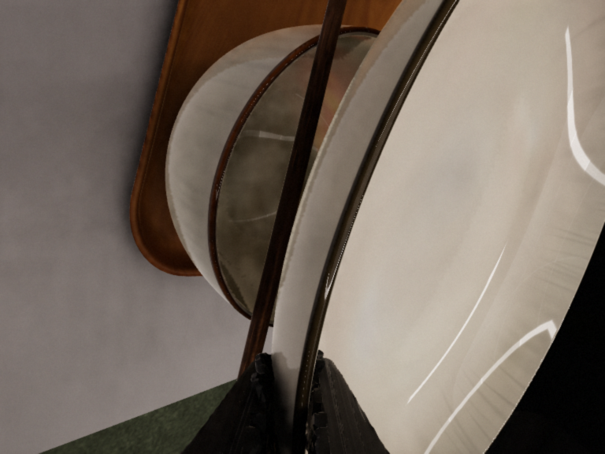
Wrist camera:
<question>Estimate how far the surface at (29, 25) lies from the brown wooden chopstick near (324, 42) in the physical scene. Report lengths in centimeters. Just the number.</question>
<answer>9.5</answer>
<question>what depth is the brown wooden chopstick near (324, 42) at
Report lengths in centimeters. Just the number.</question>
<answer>14.0</answer>
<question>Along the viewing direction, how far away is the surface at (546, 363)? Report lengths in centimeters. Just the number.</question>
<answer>110.5</answer>
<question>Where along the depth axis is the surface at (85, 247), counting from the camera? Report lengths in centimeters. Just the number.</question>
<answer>19.1</answer>
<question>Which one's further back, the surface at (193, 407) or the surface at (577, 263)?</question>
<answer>surface at (193, 407)</answer>
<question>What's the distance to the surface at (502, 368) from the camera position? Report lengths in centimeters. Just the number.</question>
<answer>19.3</answer>
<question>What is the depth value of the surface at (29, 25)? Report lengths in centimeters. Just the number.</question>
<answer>15.2</answer>
